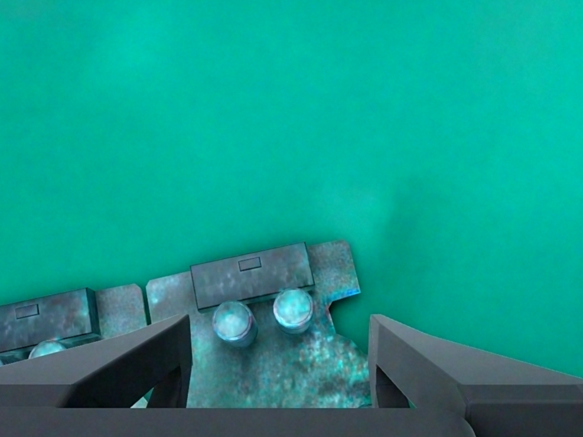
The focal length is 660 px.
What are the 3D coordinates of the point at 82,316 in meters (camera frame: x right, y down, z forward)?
(-0.056, 0.026, 0.178)

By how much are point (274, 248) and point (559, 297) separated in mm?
85

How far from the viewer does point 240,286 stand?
18.0cm

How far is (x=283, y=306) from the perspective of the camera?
0.537 feet

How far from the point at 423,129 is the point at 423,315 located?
0.185 ft

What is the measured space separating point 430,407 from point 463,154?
11.5cm

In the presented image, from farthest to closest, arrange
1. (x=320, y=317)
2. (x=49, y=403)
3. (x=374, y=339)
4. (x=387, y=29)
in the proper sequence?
(x=387, y=29)
(x=320, y=317)
(x=374, y=339)
(x=49, y=403)

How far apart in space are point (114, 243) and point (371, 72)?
0.09m

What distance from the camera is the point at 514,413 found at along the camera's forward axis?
8.3 centimetres

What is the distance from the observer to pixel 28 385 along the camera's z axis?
8.6cm

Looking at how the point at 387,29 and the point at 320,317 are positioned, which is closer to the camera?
the point at 320,317

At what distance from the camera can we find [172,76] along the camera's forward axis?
204 mm

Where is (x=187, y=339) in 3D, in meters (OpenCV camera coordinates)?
(-0.025, 0.029, 0.158)

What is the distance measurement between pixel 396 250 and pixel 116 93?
0.319 feet

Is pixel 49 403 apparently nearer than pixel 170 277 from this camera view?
Yes

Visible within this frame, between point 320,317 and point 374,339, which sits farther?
point 320,317

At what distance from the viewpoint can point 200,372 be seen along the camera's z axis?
0.18 m

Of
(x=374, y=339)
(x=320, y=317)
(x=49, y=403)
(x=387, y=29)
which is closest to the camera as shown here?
(x=49, y=403)

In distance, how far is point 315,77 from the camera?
204 mm

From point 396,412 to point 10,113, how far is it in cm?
16.4

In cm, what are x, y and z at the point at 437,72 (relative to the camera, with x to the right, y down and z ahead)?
(4.5, -4.5, 20.5)

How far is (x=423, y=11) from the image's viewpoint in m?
0.21

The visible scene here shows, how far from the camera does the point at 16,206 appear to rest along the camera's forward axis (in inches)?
7.69
